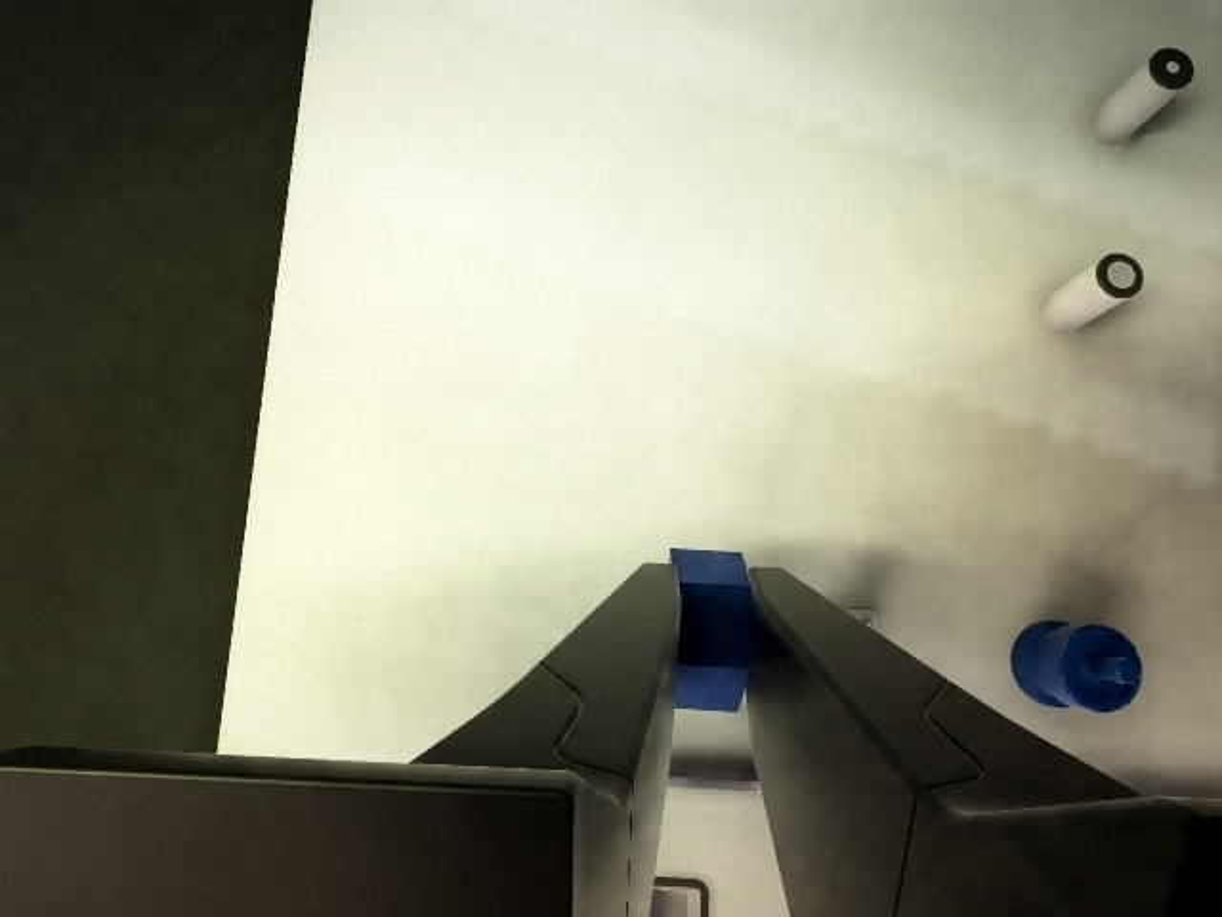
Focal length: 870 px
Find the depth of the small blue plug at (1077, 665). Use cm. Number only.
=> 14
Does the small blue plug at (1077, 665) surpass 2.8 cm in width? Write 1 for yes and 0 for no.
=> 0
